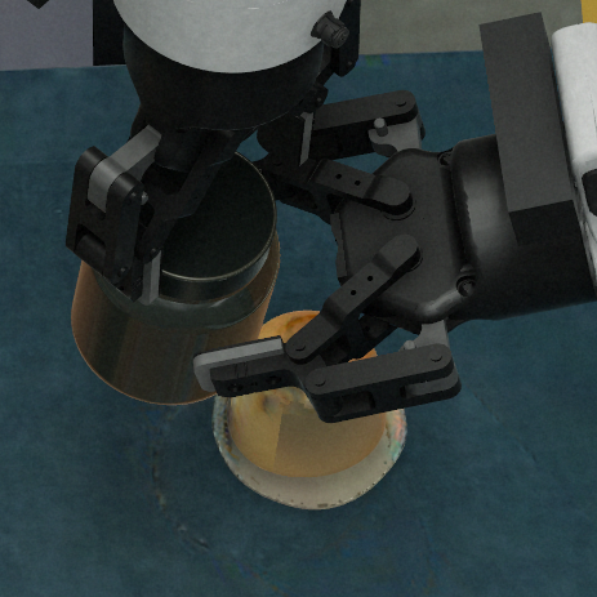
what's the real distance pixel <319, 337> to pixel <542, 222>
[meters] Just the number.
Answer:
0.11
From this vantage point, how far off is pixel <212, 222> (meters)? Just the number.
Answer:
1.45
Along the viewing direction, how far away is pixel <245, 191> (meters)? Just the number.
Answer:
1.46
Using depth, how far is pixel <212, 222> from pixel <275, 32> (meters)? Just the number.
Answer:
0.17
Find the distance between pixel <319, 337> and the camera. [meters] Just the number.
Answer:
1.46
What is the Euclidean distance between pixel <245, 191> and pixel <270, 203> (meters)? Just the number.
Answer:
0.01
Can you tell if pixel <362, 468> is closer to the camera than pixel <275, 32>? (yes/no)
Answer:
no
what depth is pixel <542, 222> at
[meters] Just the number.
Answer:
1.41
